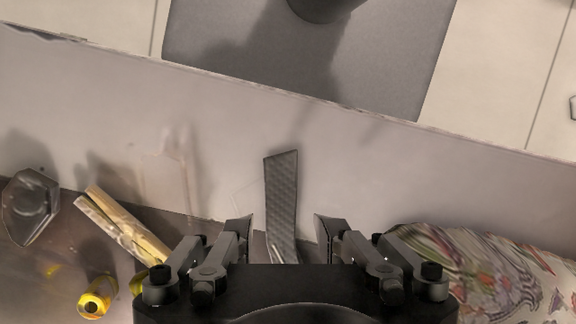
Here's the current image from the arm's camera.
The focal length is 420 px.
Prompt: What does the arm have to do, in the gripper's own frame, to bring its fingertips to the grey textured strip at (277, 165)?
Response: Left by 0.3 centimetres; up by 2.7 centimetres; forward by 1.7 centimetres

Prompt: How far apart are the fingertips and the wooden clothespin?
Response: 9.1 centimetres

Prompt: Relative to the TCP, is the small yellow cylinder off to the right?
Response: No

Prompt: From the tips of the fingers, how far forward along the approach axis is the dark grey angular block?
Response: 0.7 centimetres

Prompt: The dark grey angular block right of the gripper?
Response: No

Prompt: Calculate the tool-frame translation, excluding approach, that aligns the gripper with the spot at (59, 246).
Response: Left by 13.5 centimetres; down by 2.3 centimetres

